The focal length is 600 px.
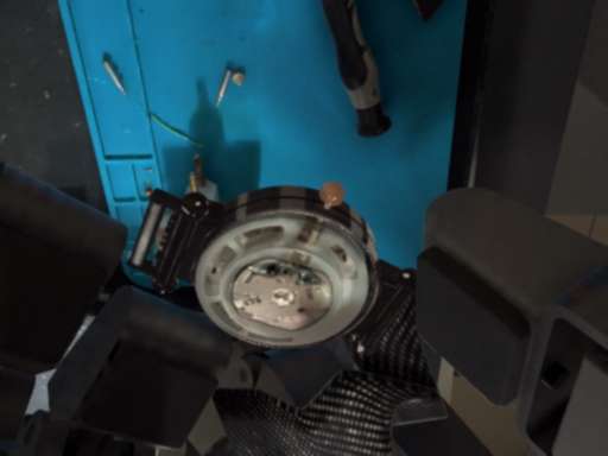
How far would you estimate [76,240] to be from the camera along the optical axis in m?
0.099

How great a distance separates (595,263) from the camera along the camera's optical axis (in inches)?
3.41

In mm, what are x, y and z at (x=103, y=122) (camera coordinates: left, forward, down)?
(108, 325, -57)

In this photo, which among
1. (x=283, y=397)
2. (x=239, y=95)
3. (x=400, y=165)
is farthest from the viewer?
(x=400, y=165)

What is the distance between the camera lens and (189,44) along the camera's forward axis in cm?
30.2

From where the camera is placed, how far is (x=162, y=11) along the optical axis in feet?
0.960

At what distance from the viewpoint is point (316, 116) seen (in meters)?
0.324

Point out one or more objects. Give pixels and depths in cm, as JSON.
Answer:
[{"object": "black wristwatch", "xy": [390, 337], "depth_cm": 12.6}, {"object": "round watch", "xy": [265, 296], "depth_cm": 10.8}, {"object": "copper-brown watch crown", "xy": [331, 189], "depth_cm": 9.9}]

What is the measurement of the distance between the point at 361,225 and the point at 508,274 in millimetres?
28

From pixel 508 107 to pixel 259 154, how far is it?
20.6cm

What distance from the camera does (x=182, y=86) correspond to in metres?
0.314

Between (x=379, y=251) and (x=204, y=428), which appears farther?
(x=379, y=251)

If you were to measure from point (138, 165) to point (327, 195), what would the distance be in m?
0.261

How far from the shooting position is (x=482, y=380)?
0.096 metres

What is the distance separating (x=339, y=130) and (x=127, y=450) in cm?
23.5

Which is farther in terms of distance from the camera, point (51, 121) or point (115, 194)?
point (115, 194)

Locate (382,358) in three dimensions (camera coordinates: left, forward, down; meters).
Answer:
(-0.017, 0.131, 0.028)

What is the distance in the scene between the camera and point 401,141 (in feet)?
1.090
